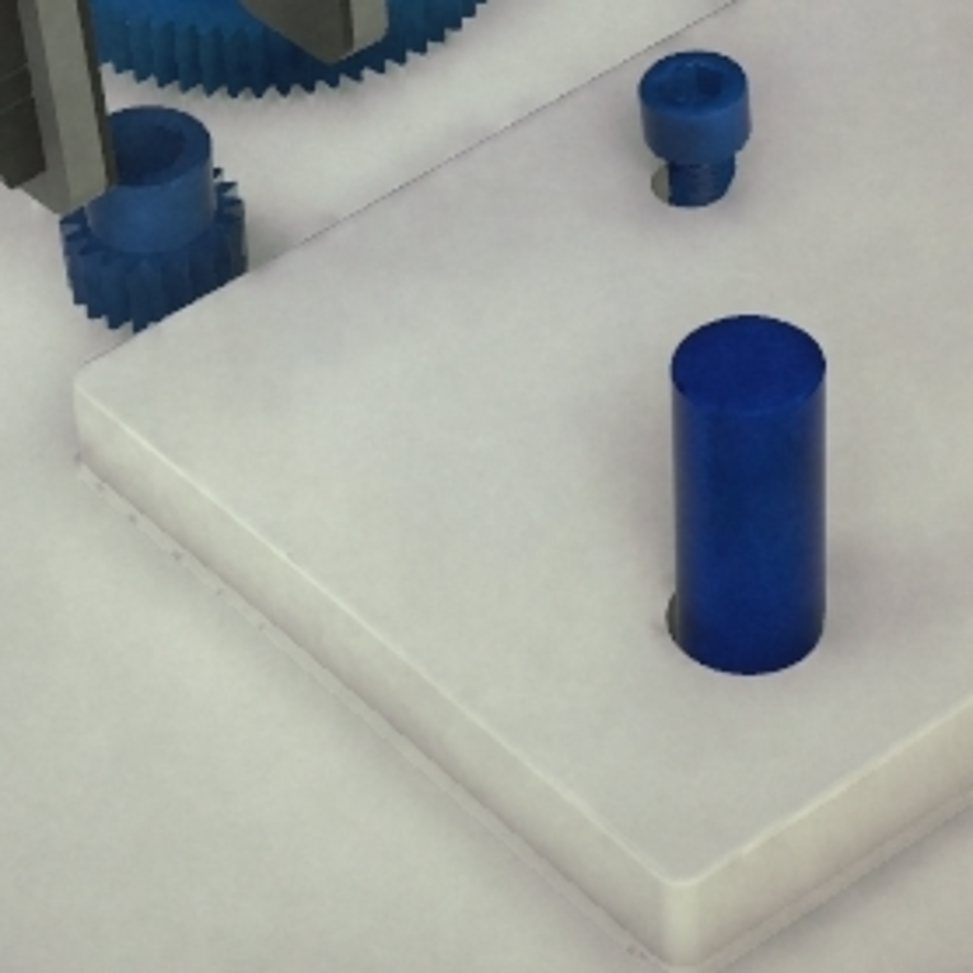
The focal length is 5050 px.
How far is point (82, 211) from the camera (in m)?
0.601
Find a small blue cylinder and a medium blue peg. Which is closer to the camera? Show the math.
Small blue cylinder: pixel (694, 141), depth ≈ 58.1 cm
Medium blue peg: pixel (761, 474), depth ≈ 51.5 cm
Compare the depths: 51.5 < 58.1
Closer: medium blue peg
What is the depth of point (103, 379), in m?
0.573
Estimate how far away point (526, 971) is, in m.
0.521
